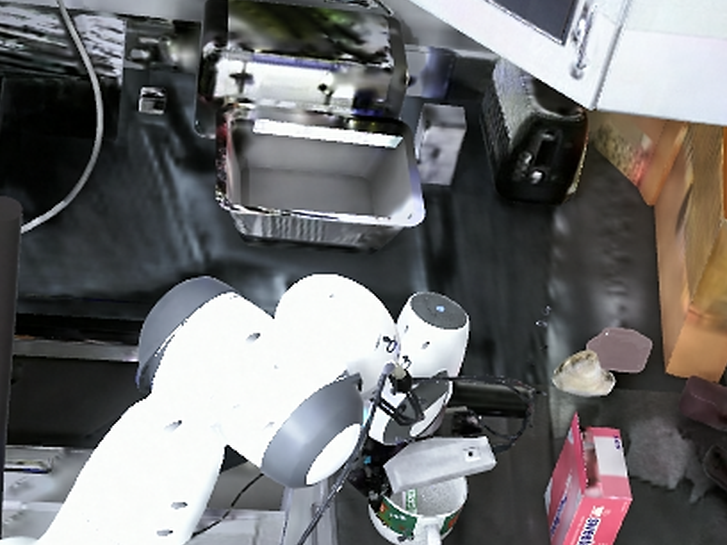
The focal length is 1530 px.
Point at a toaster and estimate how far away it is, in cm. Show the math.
Location: (341, 63)
Endpoints: (196, 67), (408, 67)
Span in pixels = 408 - 196 = 212 px
Real span ≈ 35.0 cm
Depth = focal length · real span / span in pixels = 1530 · 35.0 / 212 = 252.6 cm
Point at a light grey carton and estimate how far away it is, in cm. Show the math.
Location: (439, 150)
Endpoints: (428, 183), (447, 105)
Span in pixels = √((447 - 428)² + (183 - 105)²) = 80 px
Real span ≈ 14.0 cm
Depth = focal length · real span / span in pixels = 1530 · 14.0 / 80 = 267.8 cm
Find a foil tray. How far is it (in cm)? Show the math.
Location: (296, 191)
Endpoints: (216, 172), (420, 187)
Span in pixels = √((420 - 216)² + (187 - 172)²) = 205 px
Real span ≈ 32.5 cm
Depth = focal length · real span / span in pixels = 1530 · 32.5 / 205 = 242.6 cm
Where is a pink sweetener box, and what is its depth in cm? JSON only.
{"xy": [576, 504], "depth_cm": 198.5}
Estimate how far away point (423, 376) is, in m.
1.70
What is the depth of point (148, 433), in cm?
126.3
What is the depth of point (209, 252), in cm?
239.3
